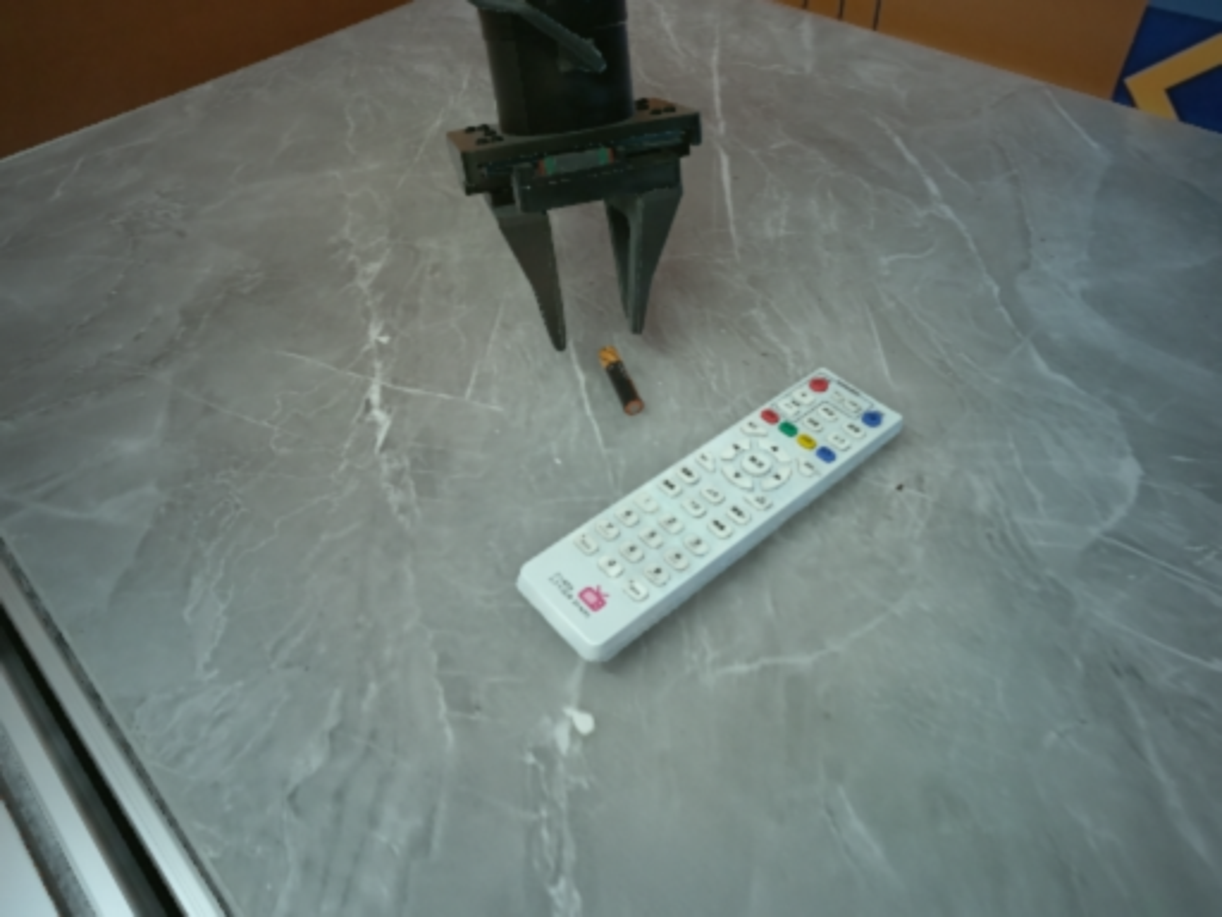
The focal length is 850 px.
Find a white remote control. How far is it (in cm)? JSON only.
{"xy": [628, 579], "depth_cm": 32.1}
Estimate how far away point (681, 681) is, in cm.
31.8
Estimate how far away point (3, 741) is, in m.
0.329
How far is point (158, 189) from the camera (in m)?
0.593
